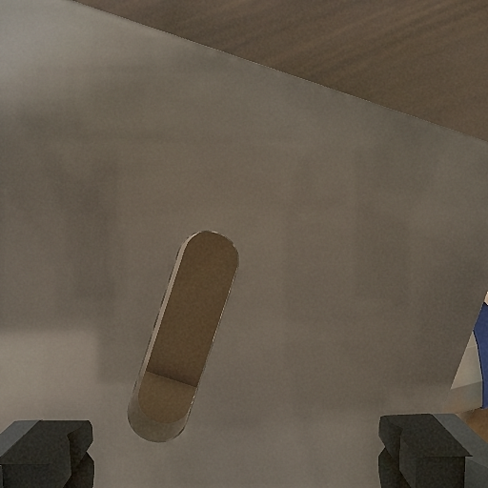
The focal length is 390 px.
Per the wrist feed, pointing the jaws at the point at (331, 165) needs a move up.
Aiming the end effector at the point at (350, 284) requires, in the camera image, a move up.
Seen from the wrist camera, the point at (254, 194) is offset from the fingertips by 4 millimeters to the right.
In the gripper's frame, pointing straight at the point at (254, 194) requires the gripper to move up.
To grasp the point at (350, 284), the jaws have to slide right.
